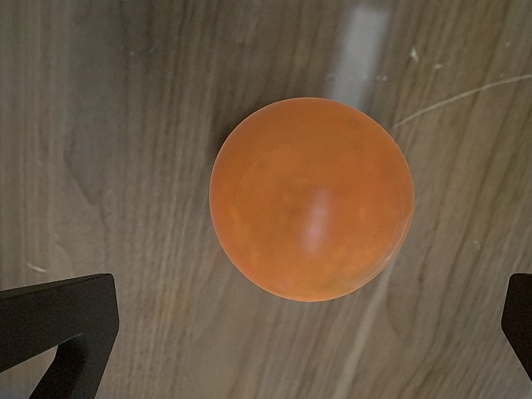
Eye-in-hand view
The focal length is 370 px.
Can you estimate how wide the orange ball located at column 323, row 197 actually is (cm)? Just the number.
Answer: 6.9
